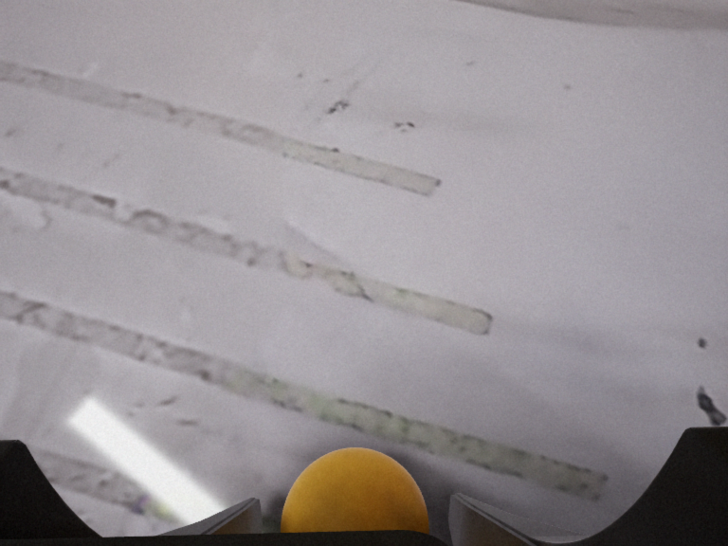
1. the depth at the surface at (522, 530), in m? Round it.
0.10
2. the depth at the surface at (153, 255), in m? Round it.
0.19
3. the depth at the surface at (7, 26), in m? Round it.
0.22
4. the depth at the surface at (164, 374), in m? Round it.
0.17
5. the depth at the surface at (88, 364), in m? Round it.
0.17
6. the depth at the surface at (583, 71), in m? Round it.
0.22
